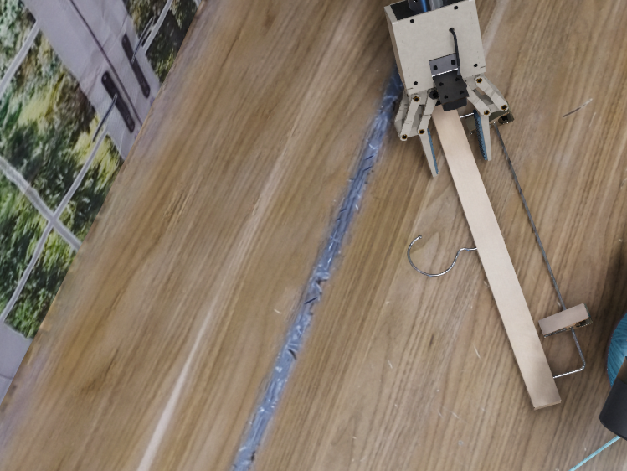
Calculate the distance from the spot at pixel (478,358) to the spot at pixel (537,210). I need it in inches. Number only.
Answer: 6.8
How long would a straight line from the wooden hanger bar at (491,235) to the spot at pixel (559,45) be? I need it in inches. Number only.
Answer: 9.7
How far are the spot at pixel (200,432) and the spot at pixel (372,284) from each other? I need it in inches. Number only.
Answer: 9.3
